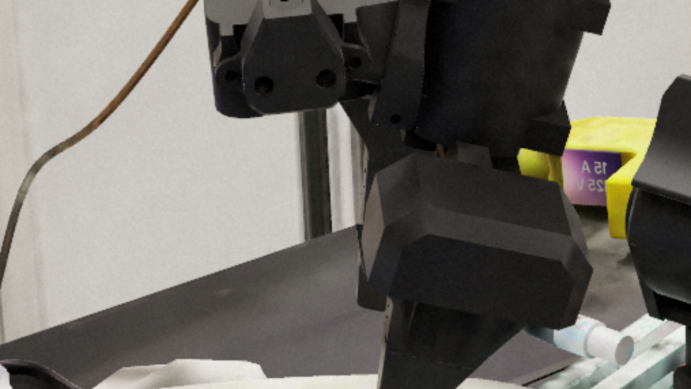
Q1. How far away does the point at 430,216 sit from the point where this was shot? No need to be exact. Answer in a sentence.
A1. The camera sees the point at 430,216 at a depth of 3ft.

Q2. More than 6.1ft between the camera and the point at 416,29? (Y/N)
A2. N

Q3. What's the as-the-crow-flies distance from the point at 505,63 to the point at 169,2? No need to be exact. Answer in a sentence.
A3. The 3D distance between the point at 505,63 and the point at 169,2 comes to 4ft.

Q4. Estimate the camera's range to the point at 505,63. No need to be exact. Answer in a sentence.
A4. In this image, the depth of the point at 505,63 is roughly 4ft.

